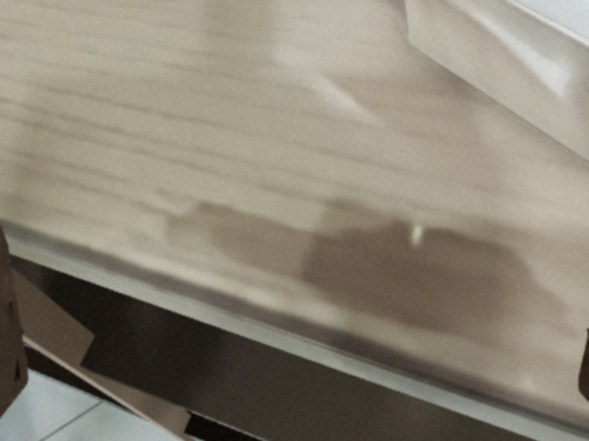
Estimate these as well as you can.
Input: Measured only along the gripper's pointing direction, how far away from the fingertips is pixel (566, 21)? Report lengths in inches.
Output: Pixel (566, 21) is 3.1 inches ahead.
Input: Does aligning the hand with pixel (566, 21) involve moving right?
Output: yes
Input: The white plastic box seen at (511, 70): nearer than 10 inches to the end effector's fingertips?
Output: yes
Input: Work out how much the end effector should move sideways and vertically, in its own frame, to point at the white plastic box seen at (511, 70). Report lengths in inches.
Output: You'd move 2.6 inches to the right and 1.2 inches up.
